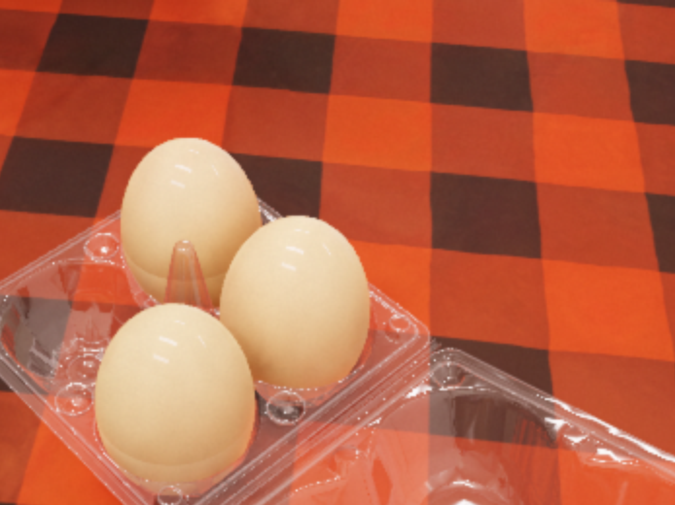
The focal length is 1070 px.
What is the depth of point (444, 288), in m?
0.373
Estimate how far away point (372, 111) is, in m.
0.429
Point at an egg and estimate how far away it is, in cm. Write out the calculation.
Location: (183, 428)
Opposite edges: (175, 303), (175, 481)
Size in pixels = 481 - 303 = 178 px
Real size ≈ 4.8 cm
Distance = focal length · real size / size in pixels = 1070 · 4.8 / 178 = 28.9 cm
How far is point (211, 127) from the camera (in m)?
0.423
